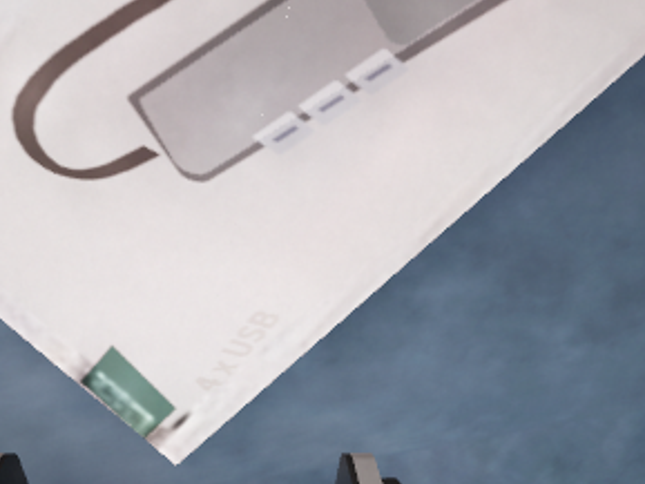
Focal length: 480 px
Relative to the camera, point [112, 43] sits at a depth of 106 mm.
The estimated depth of point [219, 121] from the camera is 113 mm.
Point [85, 242] has a depth from the camera of 110 mm.
The distance from the camera to point [90, 23] comes out to 104 mm.
